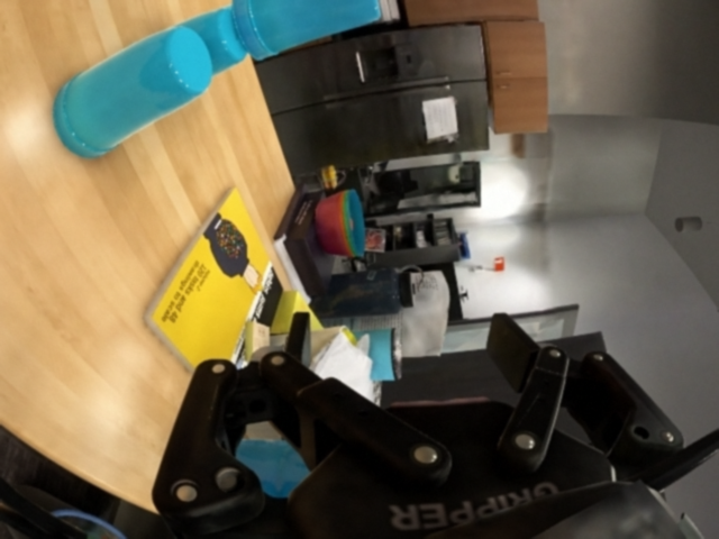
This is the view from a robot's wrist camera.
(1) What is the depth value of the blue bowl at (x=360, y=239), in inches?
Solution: 26.8 in
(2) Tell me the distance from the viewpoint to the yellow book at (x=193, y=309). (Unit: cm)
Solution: 32.1 cm
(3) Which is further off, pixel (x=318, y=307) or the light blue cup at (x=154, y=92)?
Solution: Pixel (x=318, y=307)
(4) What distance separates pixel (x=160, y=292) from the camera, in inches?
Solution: 11.2 in
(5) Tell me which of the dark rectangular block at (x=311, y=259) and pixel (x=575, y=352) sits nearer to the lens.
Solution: The dark rectangular block at (x=311, y=259)
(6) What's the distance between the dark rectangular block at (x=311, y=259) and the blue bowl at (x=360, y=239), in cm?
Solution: 14.2 cm
